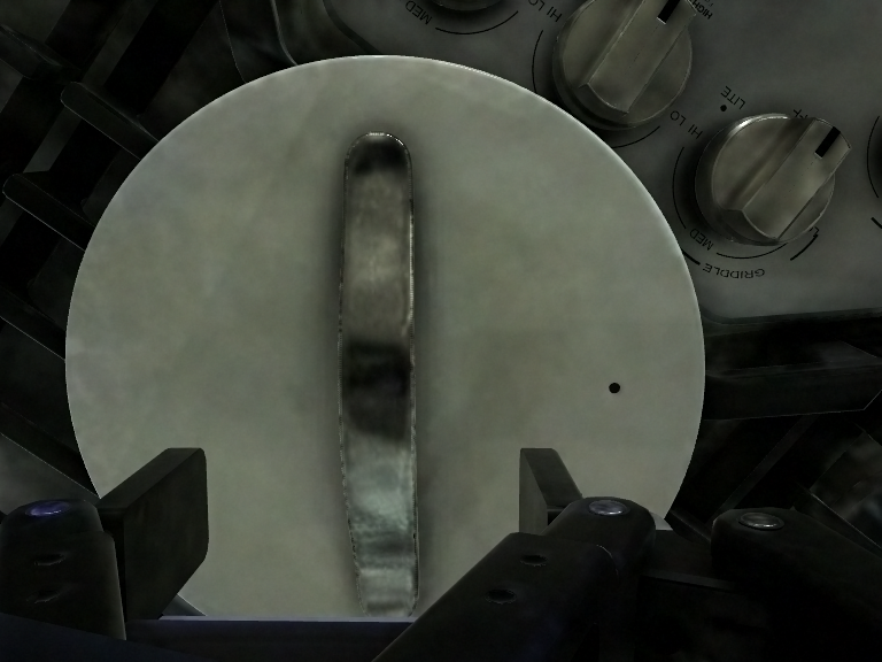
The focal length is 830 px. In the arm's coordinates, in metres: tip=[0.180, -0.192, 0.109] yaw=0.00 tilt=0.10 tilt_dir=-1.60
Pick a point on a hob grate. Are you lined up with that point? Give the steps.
Hob grate: at (90, 153)
Going straight down, the gripper lands at: (390, 383)
Offset right in the image ≈ -0.105 m
Offset up in the image ≈ 0.061 m
Image right, in the arm's axes = (cos(yaw), sin(yaw)) = (cos(0.00), sin(0.00)) = (1.000, 0.000)
Image up, in the arm's axes = (-sin(yaw), cos(yaw)) = (0.000, 1.000)
Move = offset right × image right + offset up × image up = -0.105 × (1.000, 0.000) + 0.061 × (0.000, 1.000) = (-0.105, 0.061) m
New position = tip + move = (0.180, -0.192) + (-0.105, 0.061) = (0.075, -0.131) m
Length of the move = √((-0.105)² + 0.061²) = 0.121 m
Lined up (within 0.02 m)? 0.121 ≥ 0.02, so no
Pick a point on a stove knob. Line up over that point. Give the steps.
Stove knob: at (621, 76)
Going straight down, the gripper lands at: (390, 383)
Offset right in the image ≈ 0.067 m
Offset up in the image ≈ 0.084 m
Image right, in the arm's axes = (cos(yaw), sin(yaw)) = (cos(0.00), sin(0.00)) = (1.000, 0.000)
Image up, in the arm's axes = (-sin(yaw), cos(yaw)) = (0.000, 1.000)
Move = offset right × image right + offset up × image up = 0.067 × (1.000, 0.000) + 0.084 × (0.000, 1.000) = (0.067, 0.084) m
New position = tip + move = (0.180, -0.192) + (0.067, 0.084) = (0.247, -0.108) m
Length of the move = √(0.067² + 0.084²) = 0.107 m
Lined up before moving (within 0.02 m)? 0.107 ≥ 0.02, so no
